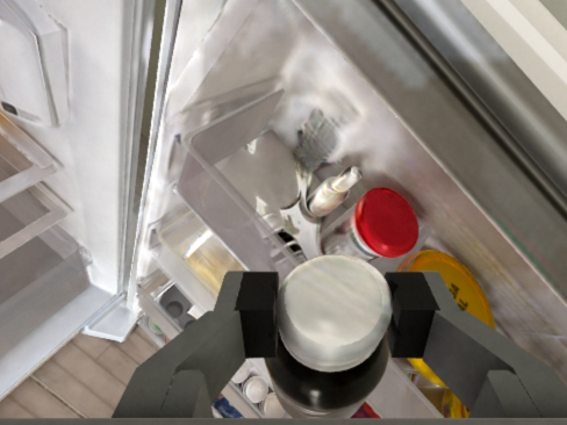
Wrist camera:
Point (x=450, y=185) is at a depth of 24.0 cm.
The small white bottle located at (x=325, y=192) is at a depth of 27.5 cm.
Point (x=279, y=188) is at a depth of 30.0 cm.
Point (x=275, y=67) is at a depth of 23.8 cm.
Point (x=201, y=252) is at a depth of 38.1 cm.
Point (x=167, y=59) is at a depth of 25.6 cm.
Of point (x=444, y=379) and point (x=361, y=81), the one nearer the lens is point (x=444, y=379).
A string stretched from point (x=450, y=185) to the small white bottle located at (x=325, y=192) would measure 9.5 cm.
